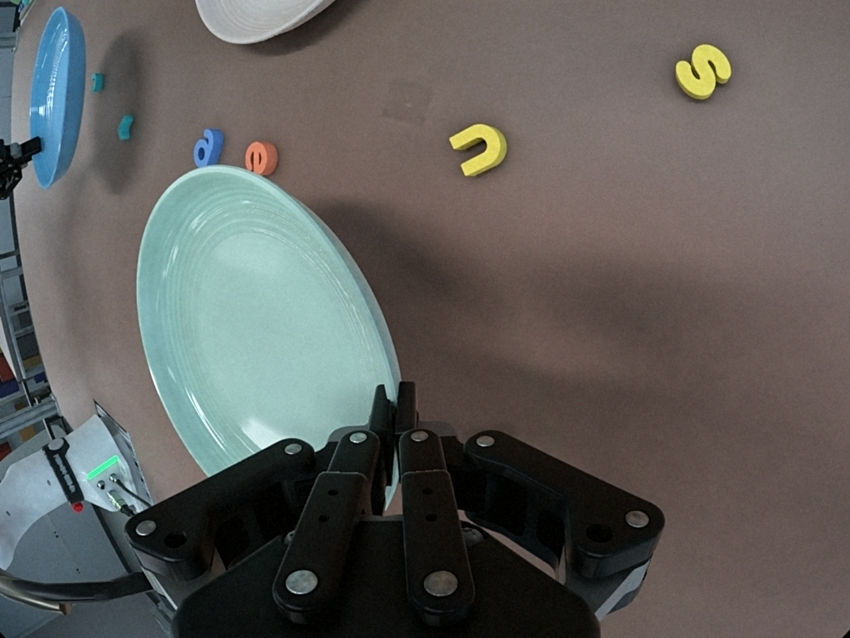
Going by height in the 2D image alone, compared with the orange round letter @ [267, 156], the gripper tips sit lower.
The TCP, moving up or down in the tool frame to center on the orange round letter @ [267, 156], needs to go 0.108 m up.
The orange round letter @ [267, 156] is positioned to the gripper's left.
